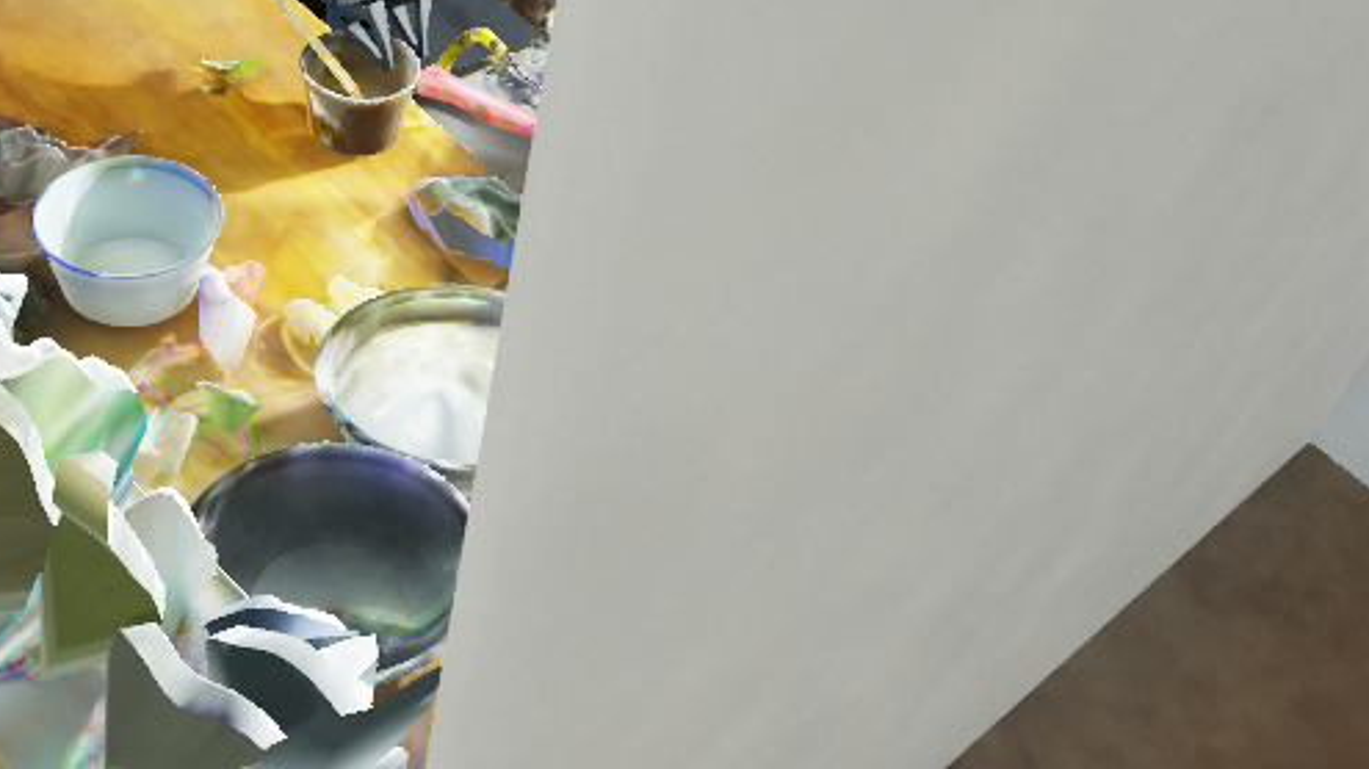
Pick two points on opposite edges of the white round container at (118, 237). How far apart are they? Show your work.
Actual size ≈ 16.4 cm
Opposite edges: (87, 317), (151, 158)
Size in pixels = √((151 − 87)² + (317 − 158)²) = 171 px
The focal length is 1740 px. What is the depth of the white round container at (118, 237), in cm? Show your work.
Distance from the camera = focal length × actual size / size in pixels = 1740 × 16.4 / 171 = 166.9 cm
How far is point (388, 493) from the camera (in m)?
1.47
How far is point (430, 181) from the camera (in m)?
1.79
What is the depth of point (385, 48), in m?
1.80
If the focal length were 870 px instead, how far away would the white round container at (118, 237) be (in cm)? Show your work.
Distance from the camera = focal length × actual size / size in pixels = 870 × 16.4 / 171 = 83.4 cm
